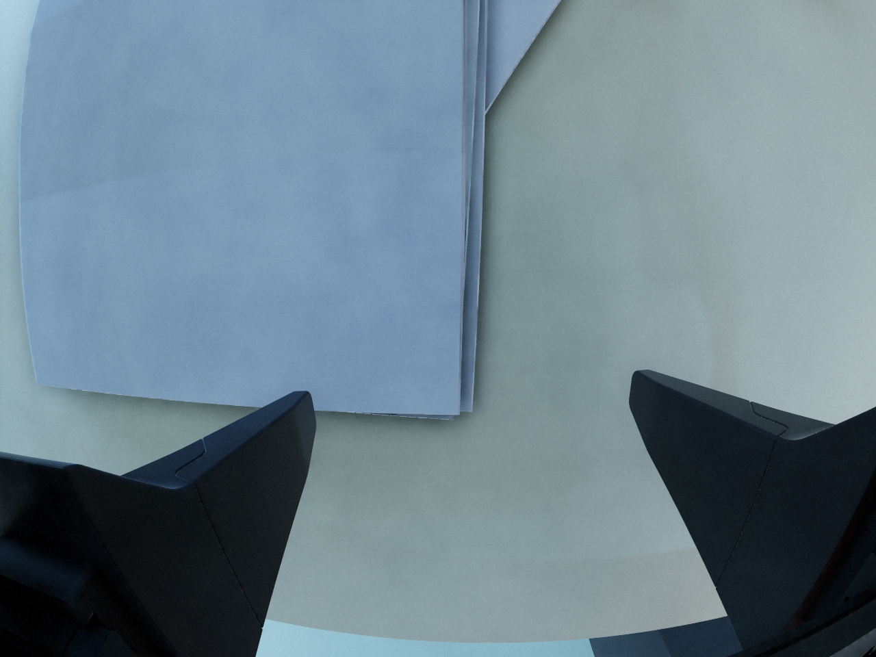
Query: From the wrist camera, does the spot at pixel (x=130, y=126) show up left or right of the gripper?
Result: From what I can see, left.
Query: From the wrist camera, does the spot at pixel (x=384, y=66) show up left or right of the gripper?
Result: From what I can see, left.
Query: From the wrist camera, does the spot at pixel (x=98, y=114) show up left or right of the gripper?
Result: From what I can see, left.
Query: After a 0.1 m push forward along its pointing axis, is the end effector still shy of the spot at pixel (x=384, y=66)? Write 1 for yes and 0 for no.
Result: 0
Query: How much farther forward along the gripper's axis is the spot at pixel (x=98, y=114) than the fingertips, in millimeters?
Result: That'd be 65 mm.
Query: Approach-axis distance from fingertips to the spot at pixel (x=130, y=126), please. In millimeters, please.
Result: Roughly 63 mm ahead of the tips.
